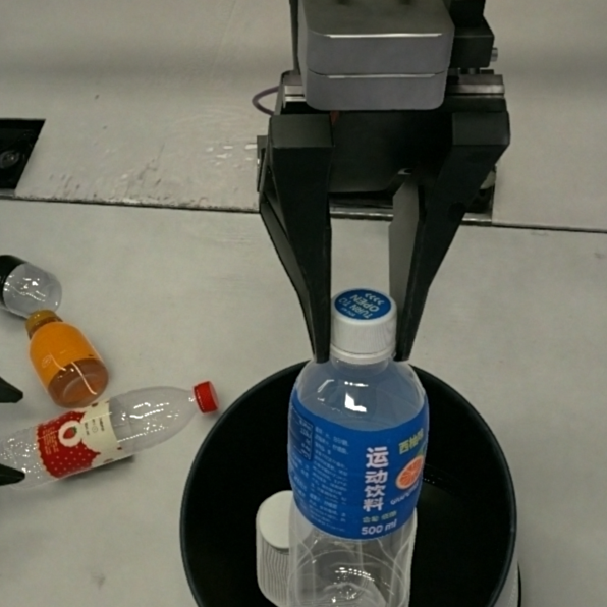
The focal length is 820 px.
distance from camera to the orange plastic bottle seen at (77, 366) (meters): 0.858
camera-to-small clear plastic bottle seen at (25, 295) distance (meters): 0.923
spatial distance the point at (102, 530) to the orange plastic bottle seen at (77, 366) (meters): 0.170
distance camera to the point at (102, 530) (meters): 0.831
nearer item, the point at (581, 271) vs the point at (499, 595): point at (499, 595)
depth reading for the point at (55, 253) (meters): 1.022
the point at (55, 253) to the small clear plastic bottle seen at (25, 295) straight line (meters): 0.113
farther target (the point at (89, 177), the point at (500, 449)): point at (89, 177)
